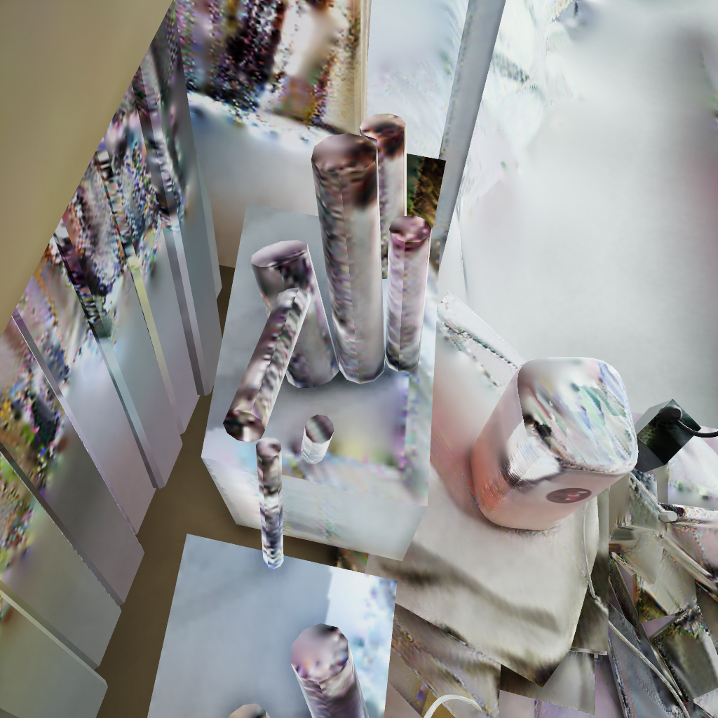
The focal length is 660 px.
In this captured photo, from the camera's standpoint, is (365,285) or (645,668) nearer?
(365,285)

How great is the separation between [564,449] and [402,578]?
0.184m

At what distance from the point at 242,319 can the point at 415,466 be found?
0.261ft

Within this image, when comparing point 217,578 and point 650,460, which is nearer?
point 217,578

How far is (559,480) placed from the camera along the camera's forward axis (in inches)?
15.91

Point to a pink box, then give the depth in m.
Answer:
(565, 421), 0.398 m

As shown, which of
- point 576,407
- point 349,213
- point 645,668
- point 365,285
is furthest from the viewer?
point 645,668

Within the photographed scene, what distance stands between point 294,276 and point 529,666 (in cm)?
41.5

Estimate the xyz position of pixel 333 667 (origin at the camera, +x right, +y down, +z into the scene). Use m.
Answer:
(-0.006, 0.070, 0.150)

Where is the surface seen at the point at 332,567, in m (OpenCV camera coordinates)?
(-0.008, 0.062, 0.197)

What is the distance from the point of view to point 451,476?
0.538m

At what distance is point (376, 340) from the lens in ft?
0.677

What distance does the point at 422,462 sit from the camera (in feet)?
0.707

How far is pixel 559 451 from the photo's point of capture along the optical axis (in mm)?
390

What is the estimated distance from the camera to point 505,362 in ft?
1.933

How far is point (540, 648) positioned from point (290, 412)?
1.227ft

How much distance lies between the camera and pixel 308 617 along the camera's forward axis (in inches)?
7.55

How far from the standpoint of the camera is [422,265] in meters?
0.188
